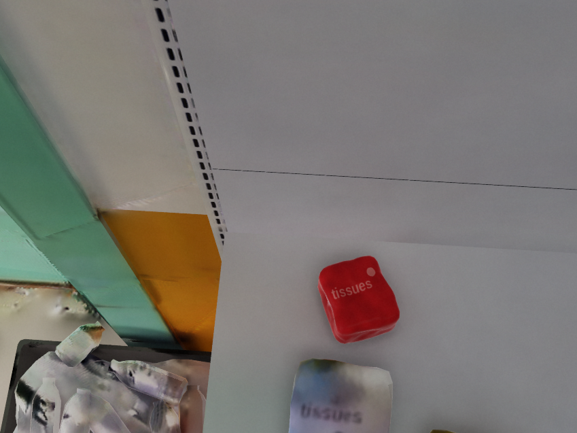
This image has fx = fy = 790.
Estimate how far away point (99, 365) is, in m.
1.78
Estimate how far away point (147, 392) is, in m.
1.70
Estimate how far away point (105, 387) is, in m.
1.75
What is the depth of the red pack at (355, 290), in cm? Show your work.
Physical size ≈ 9.2 cm
Edges: (345, 260), (371, 337)
Size in the image = √((371 − 345)² + (337 − 260)²) = 81 px
Depth = focal length × physical size / size in the image = 790 × 9.2 / 81 = 89.7 cm
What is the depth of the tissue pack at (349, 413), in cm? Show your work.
Physical size ≈ 10.5 cm
Edges: (290, 407), (390, 418)
Size in the image = √((390 − 290)² + (418 − 407)²) = 101 px
Depth = focal length × physical size / size in the image = 790 × 10.5 / 101 = 82.1 cm
